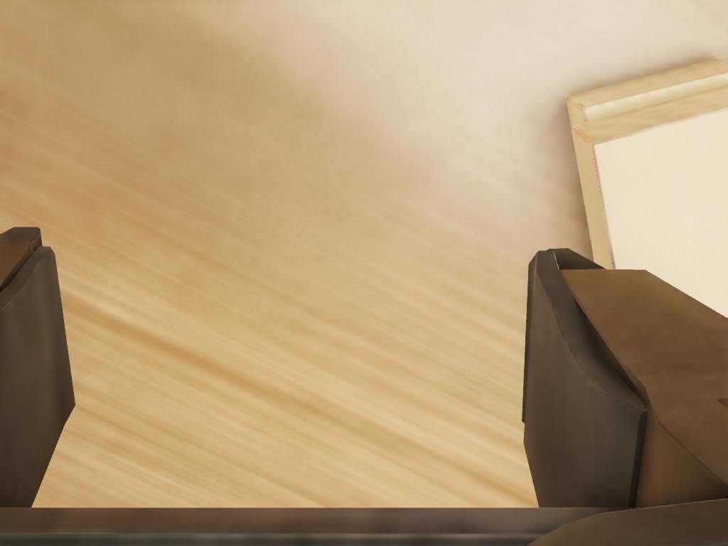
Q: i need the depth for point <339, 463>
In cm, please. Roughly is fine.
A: 20 centimeters.
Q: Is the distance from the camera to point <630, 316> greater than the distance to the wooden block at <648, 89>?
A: No.
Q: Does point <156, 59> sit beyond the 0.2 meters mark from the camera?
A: No.
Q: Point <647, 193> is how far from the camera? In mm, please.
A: 144 millimeters.
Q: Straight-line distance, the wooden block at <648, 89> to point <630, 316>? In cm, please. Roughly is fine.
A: 9 centimeters.
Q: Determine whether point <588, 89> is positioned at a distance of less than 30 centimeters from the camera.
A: Yes.
